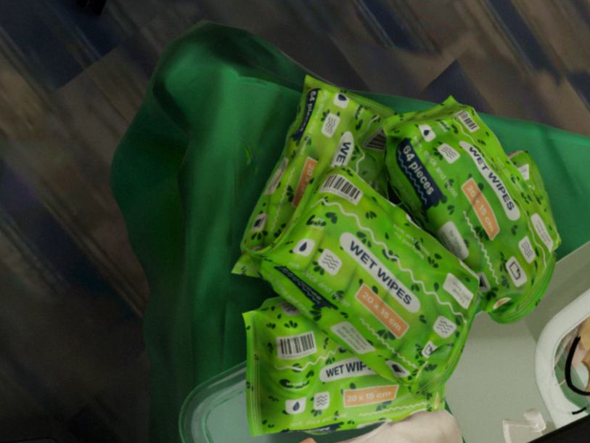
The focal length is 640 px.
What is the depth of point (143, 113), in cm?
71.2
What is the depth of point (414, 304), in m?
0.492
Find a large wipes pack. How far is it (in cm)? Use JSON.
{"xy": [428, 169], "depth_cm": 53.6}
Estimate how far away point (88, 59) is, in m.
1.288
